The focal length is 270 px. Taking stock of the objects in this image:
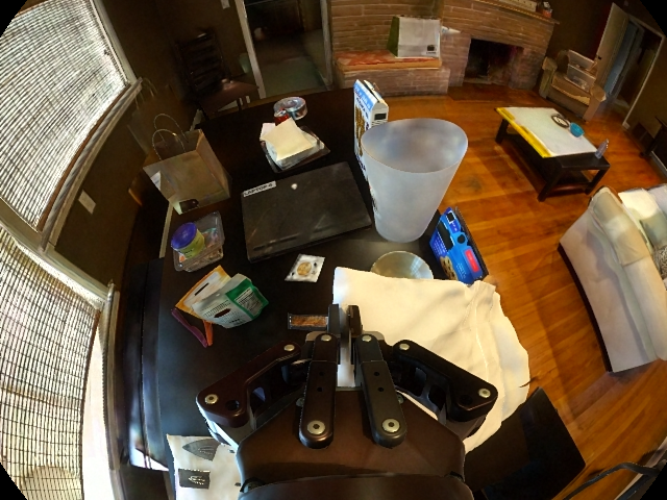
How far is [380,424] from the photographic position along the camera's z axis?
3.12 inches

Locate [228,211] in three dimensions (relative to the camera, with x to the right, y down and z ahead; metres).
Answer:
(-0.369, -0.134, 0.906)

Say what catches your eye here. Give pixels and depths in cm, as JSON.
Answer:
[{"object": "tub", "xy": [190, 232], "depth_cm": 71.3}, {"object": "clear plastic container", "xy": [213, 239], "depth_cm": 77.2}, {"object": "brown paper bag", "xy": [195, 183], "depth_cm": 81.4}, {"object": "green snack pouch", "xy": [216, 306], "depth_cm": 54.9}, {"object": "napkin tray", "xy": [324, 150], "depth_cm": 99.7}, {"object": "white translucent bin", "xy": [424, 167], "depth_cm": 70.6}]

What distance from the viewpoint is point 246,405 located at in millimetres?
92

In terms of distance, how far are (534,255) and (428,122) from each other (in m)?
1.515

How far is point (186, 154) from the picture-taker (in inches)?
27.35

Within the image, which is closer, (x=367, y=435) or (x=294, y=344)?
(x=367, y=435)

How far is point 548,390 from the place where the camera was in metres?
1.081

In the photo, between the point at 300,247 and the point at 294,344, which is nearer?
the point at 294,344

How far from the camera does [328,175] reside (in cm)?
91.9

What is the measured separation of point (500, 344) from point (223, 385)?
42.6 cm

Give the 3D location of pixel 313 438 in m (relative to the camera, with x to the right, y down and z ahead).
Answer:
(-0.007, 0.061, 0.074)

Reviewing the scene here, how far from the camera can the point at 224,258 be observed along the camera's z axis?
2.650 ft

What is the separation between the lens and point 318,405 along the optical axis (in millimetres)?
88

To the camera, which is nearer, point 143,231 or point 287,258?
point 287,258

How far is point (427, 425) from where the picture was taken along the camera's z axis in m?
0.083

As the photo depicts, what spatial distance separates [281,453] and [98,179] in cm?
165.2

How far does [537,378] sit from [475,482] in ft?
3.596
